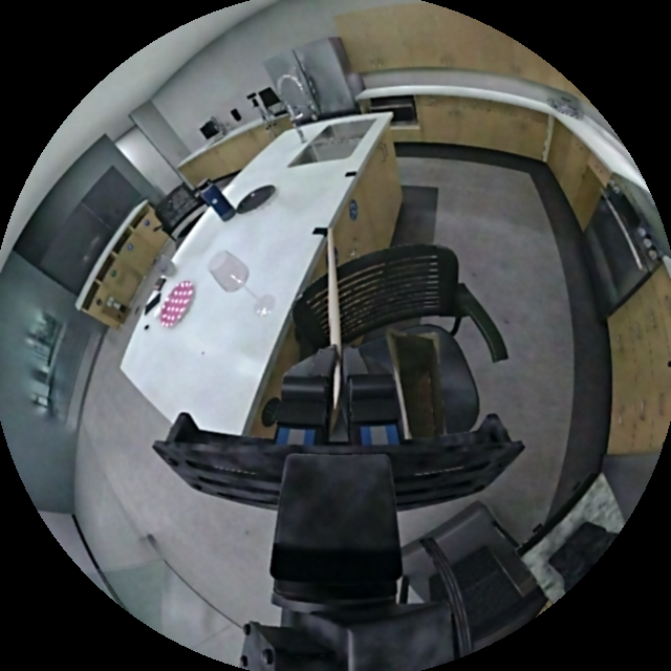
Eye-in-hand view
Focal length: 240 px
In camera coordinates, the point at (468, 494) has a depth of 0.086 meters.
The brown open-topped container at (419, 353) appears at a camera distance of 0.512 meters.
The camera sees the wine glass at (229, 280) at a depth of 0.516 meters.
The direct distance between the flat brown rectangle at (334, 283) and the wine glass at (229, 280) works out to 0.427 meters.
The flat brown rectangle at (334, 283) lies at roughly 0.184 meters from the camera.
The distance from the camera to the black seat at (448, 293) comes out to 0.634 meters.
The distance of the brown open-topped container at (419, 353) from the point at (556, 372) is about 1.342 meters.
